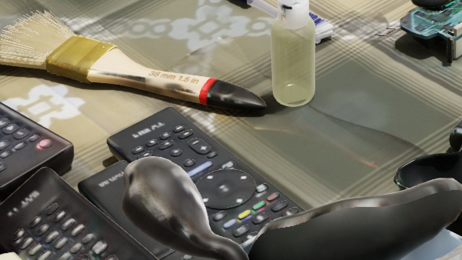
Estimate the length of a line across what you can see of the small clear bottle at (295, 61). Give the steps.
True size ≈ 2.6 cm
Edge pixels: (271, 61), (314, 61)
Apparent size = 314 − 271 = 43 px
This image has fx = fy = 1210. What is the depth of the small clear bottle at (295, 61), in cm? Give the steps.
Depth = focal length × true size ÷ apparent size = 1210 × 2.6 ÷ 43 = 73.2 cm
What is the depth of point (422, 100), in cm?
74.1
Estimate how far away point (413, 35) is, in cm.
77.3
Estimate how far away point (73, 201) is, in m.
0.640
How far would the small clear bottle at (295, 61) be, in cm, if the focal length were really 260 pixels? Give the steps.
Depth = focal length × true size ÷ apparent size = 260 × 2.6 ÷ 43 = 15.7 cm
